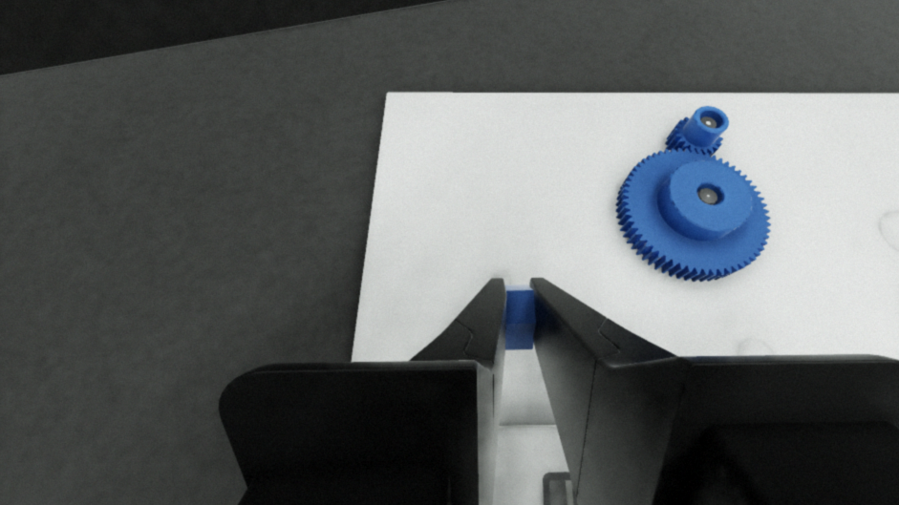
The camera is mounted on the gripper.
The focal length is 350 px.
[request] L/R offset to the small blue gear at [688, 132] from the tips, in centimetres?
[reply] Right by 8.6 cm.
[request] Give the lateral move that would center the gripper on the large blue gear at [738, 237]. [centimetres]
[reply] Right by 9.7 cm.
[request] Please tell me how far I should go up or down in the end effector's frame to center on the large blue gear at [738, 237]. [centimetres]
[reply] Up by 0.5 cm.
[request] Tell me how much farther the gripper must advance to line up with the large blue gear at [738, 237]. [centimetres]
[reply] Approx. 3.6 cm.
[request] If the hand keeps moving straight where it points, how far until the fingertips are level with the small blue gear at [688, 132], in centimetres?
[reply] Approx. 6.9 cm.
